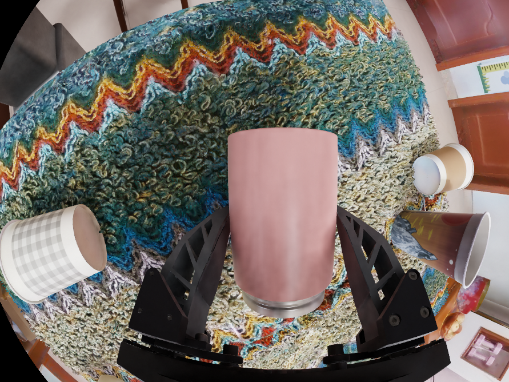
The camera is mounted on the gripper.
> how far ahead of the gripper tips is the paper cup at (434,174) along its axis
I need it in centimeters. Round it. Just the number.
9
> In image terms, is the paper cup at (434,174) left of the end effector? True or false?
false
